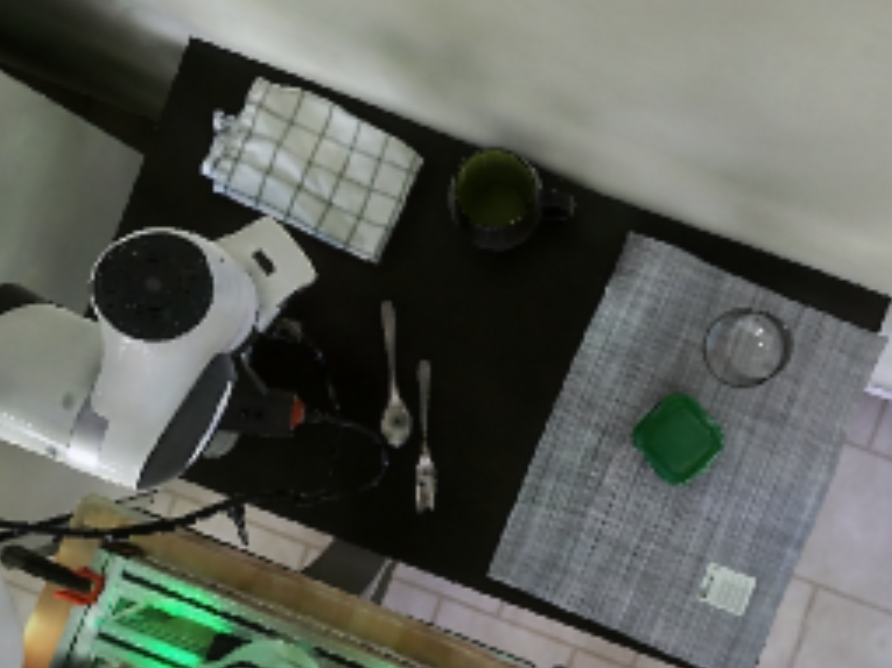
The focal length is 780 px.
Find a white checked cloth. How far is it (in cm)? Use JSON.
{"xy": [292, 134], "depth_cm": 91.9}
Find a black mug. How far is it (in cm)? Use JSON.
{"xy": [498, 208], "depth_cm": 93.0}
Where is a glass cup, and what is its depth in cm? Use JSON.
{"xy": [753, 358], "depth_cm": 92.1}
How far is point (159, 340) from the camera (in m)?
0.48
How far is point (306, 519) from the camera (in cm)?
93.6
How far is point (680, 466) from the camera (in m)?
0.90
